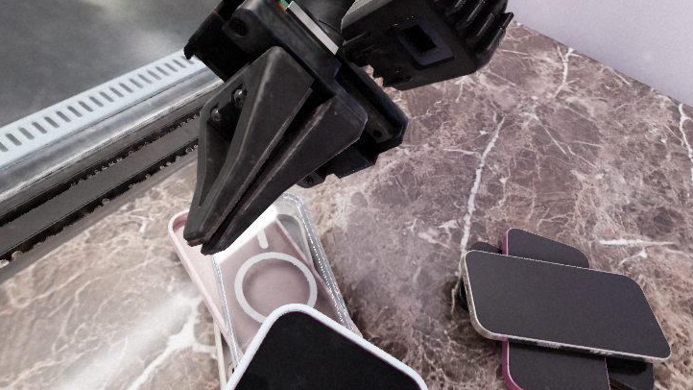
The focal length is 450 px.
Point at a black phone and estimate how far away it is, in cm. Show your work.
Location: (514, 302)
Endpoints: (465, 292), (657, 321)
Apparent span = sqrt((657 - 465)**2 + (321 - 292)**2) = 194 px
Actual span ~ 14.9 cm
Depth = focal length * actual span / apparent span = 450 * 14.9 / 194 = 34.6 cm
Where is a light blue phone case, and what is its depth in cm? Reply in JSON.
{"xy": [266, 326], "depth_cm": 18.1}
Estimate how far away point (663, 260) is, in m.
0.423
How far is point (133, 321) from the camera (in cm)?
29.7
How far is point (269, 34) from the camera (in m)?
0.179
